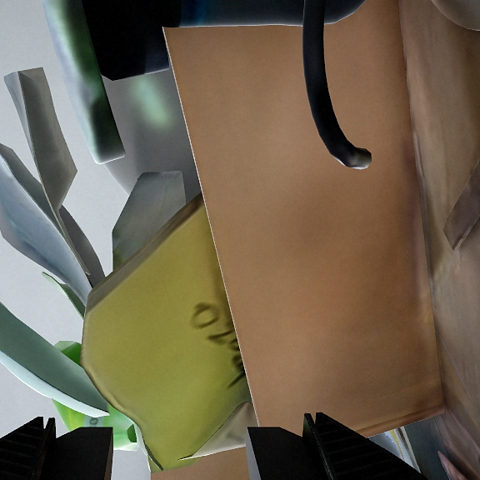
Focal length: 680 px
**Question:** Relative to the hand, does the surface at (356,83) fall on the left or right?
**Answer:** Right

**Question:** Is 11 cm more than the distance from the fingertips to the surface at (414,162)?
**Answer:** Nope

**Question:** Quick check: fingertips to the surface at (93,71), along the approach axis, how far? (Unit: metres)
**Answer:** 0.044 m

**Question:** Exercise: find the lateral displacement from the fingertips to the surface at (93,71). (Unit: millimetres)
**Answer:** 25 mm left

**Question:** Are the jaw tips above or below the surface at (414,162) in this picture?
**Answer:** Below

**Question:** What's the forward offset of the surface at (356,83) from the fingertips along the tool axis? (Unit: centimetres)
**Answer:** 17.2 cm

